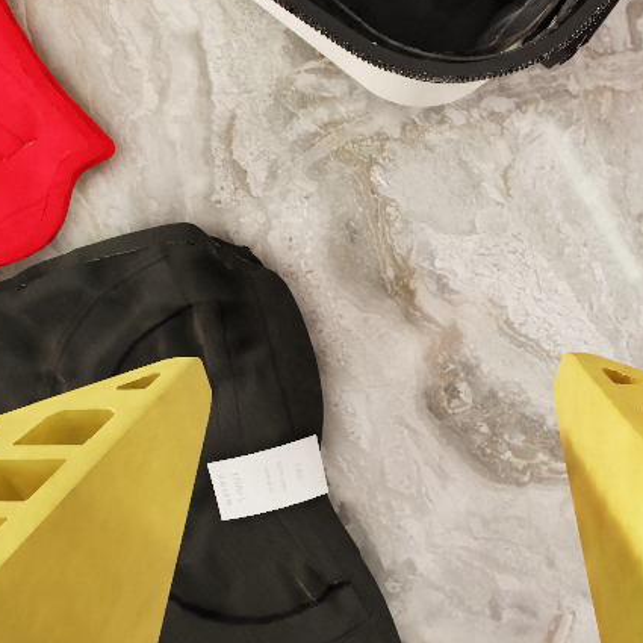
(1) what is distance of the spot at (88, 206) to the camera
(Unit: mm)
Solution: It's about 249 mm away.
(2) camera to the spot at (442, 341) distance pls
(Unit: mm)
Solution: The spot at (442, 341) sits about 255 mm away.
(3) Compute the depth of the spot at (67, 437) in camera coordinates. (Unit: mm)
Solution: The camera is 93 mm from the spot at (67, 437).
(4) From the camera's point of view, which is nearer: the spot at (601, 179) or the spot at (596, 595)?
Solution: That would be the spot at (596, 595).
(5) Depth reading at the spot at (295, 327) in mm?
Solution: Roughly 240 mm.
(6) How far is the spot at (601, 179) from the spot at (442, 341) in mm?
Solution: They're about 120 mm apart.
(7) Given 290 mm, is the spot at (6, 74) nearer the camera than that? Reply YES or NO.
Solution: YES
